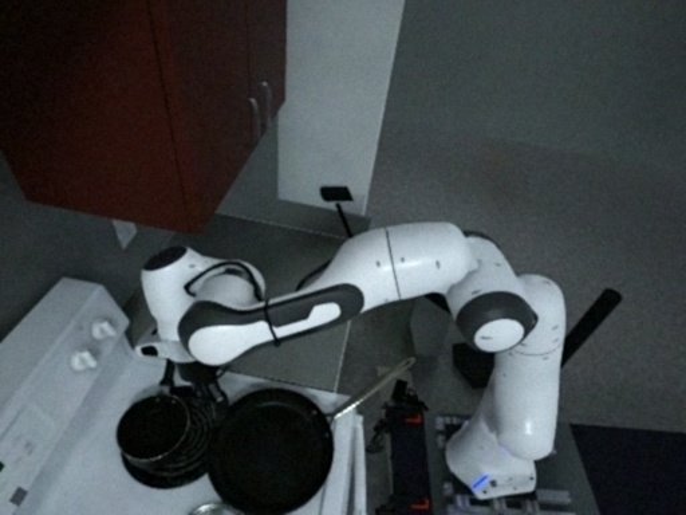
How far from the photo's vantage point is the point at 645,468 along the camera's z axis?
1202 millimetres

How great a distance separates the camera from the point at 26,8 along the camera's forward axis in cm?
53.5

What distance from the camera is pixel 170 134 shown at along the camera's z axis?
0.62 meters

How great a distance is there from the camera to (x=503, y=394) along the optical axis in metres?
0.80

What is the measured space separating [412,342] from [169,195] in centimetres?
180.1

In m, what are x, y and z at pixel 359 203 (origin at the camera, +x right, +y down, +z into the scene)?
(0.053, -0.171, 1.364)

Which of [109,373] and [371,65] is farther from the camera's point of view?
[371,65]

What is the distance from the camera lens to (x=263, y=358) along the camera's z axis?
1.11 metres

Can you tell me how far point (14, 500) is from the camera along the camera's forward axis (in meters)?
0.70

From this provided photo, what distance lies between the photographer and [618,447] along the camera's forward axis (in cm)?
124.0

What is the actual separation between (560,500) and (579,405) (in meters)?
1.23

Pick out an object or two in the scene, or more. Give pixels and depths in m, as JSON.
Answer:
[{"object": "small black pot", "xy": [145, 440], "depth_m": 0.924}, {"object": "large black frying pan", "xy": [286, 428], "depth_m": 0.974}]

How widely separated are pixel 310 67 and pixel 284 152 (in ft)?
0.88

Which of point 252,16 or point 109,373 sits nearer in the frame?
point 252,16

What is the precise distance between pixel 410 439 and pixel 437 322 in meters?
1.14

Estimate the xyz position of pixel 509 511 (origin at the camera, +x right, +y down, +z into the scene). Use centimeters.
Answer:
(40.7, 62.0, 105.5)

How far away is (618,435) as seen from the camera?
1.27 m

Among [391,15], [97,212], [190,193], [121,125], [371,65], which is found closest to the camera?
[121,125]
